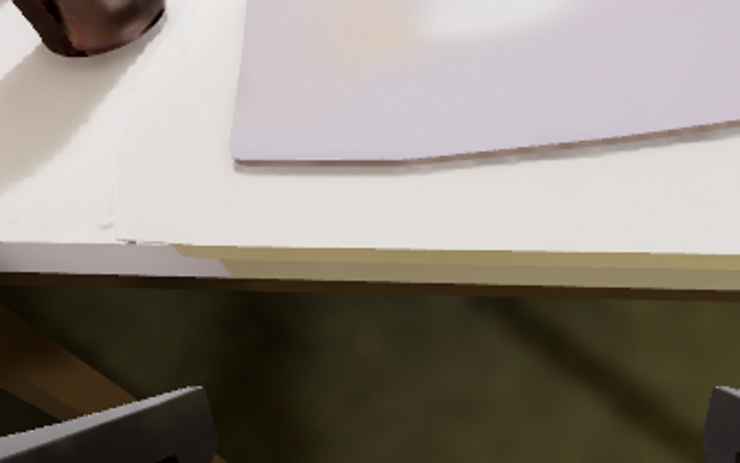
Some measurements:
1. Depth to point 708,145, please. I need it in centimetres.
Roughly 22.3 centimetres.
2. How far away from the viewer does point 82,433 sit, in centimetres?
Looks like 8.6 centimetres.
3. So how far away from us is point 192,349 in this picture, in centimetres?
125.6 centimetres from the camera.
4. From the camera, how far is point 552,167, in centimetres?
About 23.7 centimetres from the camera.
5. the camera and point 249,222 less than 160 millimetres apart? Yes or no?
no
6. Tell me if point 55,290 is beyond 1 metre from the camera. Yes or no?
yes
